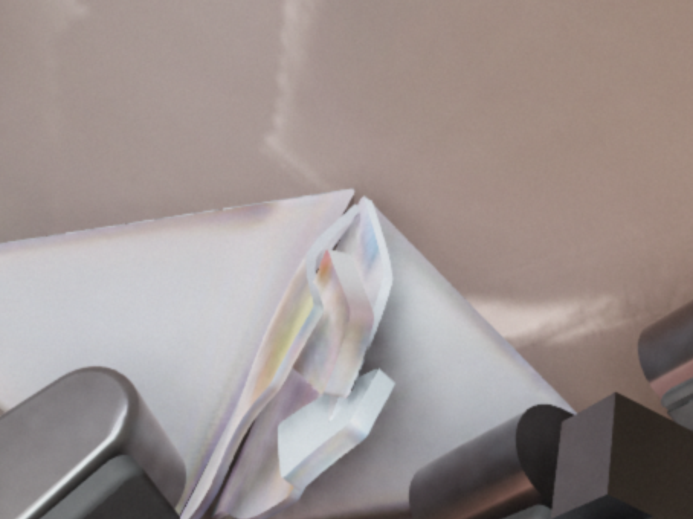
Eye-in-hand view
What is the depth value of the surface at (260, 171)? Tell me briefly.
Roughly 14.8 centimeters.
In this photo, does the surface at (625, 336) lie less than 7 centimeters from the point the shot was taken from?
no
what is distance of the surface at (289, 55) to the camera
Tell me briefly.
14.4 centimeters or so.
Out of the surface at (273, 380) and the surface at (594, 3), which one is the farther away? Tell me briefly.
The surface at (594, 3) is deeper.
